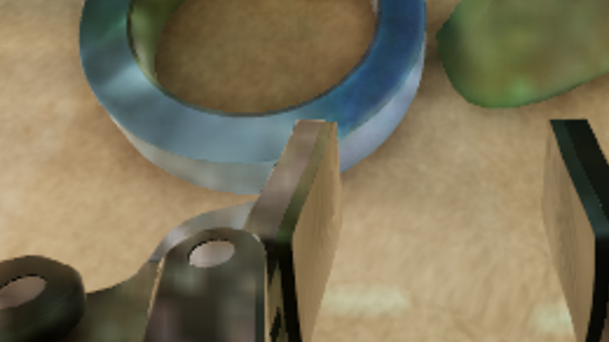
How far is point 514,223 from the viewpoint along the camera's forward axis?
0.20 meters

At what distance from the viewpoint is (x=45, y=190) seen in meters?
0.22

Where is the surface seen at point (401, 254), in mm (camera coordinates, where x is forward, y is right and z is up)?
(197, 31, -25)

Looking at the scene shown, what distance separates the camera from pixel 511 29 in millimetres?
181

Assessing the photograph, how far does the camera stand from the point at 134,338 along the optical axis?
0.08 metres

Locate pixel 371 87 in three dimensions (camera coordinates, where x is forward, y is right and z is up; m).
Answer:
(0.194, 0.021, 0.025)

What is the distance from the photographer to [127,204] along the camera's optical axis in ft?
0.71

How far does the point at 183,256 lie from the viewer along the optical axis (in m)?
0.08

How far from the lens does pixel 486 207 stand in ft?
0.65

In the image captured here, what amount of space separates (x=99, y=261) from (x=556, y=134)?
148 mm

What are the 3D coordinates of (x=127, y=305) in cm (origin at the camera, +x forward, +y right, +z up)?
(8.5, -1.9, -1.5)

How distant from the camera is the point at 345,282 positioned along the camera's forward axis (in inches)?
7.72

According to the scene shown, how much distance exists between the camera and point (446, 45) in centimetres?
21.3
